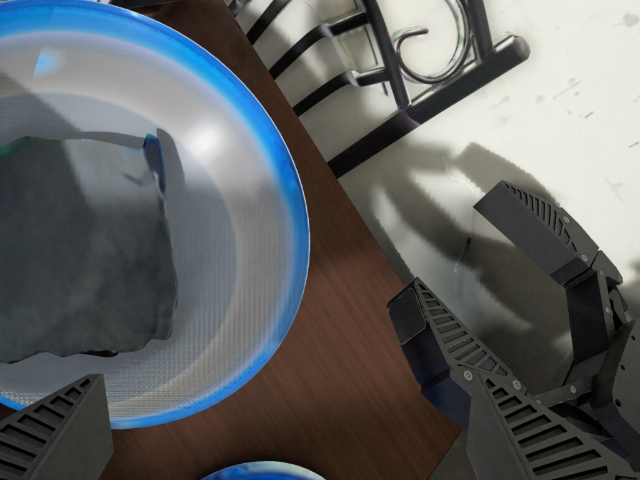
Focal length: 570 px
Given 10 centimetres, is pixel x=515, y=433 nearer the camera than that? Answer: no
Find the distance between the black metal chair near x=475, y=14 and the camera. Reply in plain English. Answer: Close to 40.7 centimetres.
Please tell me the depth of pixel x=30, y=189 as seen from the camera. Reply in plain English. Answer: Maybe 29.0 centimetres.
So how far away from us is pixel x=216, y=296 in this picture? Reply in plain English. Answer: 31.5 centimetres or so.
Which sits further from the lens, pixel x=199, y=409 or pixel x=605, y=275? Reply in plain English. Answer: Pixel x=605, y=275 is deeper.
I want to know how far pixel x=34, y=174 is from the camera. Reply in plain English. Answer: It's 29.1 centimetres away.
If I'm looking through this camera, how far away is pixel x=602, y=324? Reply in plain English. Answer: That's 32.4 centimetres.
